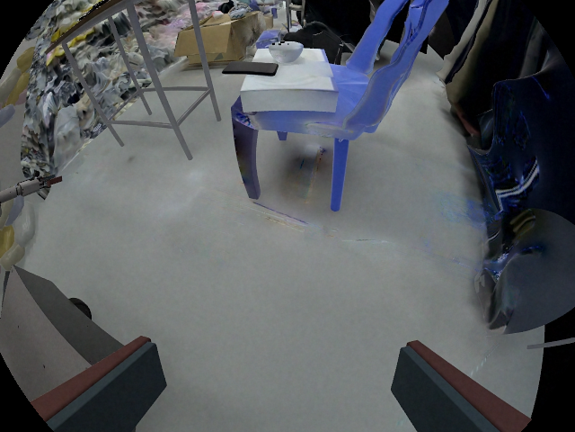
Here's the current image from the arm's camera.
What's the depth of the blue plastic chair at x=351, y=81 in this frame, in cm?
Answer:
Depth: 56.1 cm.
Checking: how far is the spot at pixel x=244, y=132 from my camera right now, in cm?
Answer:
It's 53.7 cm away.
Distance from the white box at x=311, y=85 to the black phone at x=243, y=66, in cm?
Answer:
Estimated: 18.7 cm.
